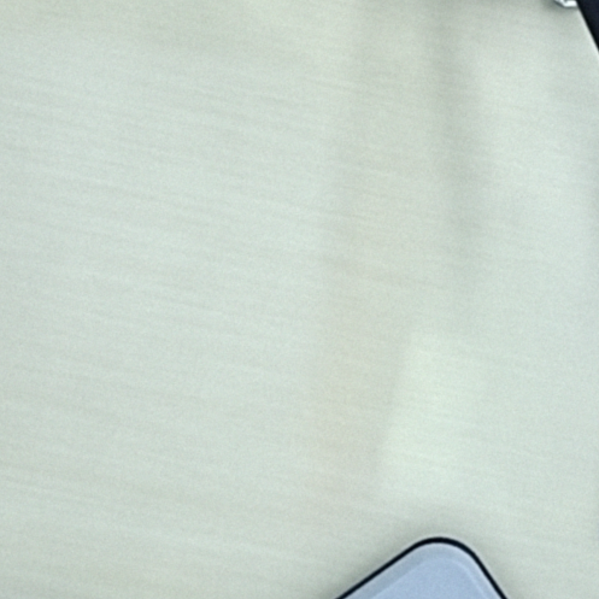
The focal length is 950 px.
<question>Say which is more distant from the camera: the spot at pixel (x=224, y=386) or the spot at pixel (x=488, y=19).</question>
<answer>The farther one is the spot at pixel (x=488, y=19).</answer>
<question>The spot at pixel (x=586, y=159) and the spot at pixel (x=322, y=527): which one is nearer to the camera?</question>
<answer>the spot at pixel (x=322, y=527)</answer>
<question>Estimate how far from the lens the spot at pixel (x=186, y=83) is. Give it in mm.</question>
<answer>Around 399 mm.</answer>
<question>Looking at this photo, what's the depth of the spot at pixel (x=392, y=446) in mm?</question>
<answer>Looks like 353 mm.</answer>
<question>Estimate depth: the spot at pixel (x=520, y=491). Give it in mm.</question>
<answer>The spot at pixel (x=520, y=491) sits about 350 mm away.</answer>
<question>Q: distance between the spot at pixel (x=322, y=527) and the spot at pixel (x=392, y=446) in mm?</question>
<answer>Somewhere around 40 mm.</answer>
